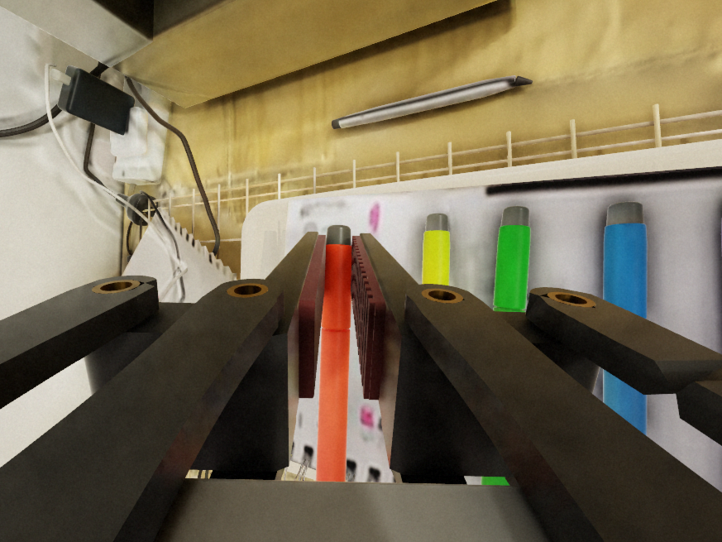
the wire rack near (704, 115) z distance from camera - 0.17 m
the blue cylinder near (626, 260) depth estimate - 0.12 m
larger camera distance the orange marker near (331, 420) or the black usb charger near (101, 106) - The black usb charger
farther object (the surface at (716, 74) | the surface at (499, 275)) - The surface at (716, 74)
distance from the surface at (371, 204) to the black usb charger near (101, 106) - 0.32 m
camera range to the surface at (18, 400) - 0.29 m
